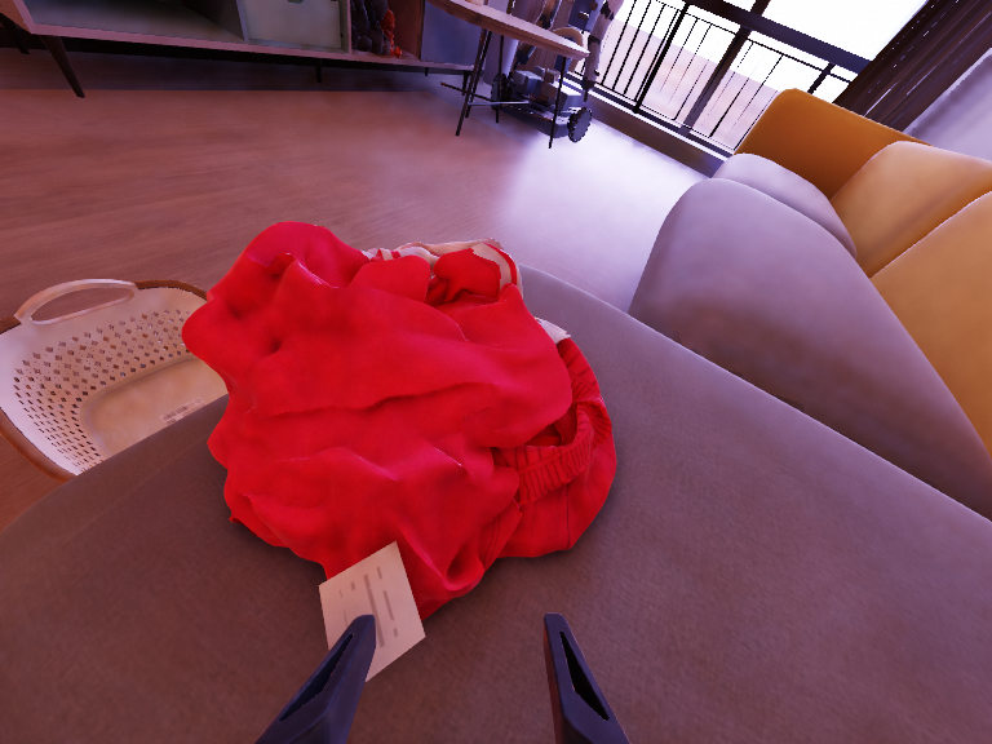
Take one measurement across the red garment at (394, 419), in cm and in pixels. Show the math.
Real span ≈ 20.9 cm
Edges: (257, 236), (497, 555)
Span in the image = √((497 − 257)² + (555 − 236)²) = 399 px
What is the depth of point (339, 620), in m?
0.108
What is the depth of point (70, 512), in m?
0.168
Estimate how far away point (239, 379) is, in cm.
16.3
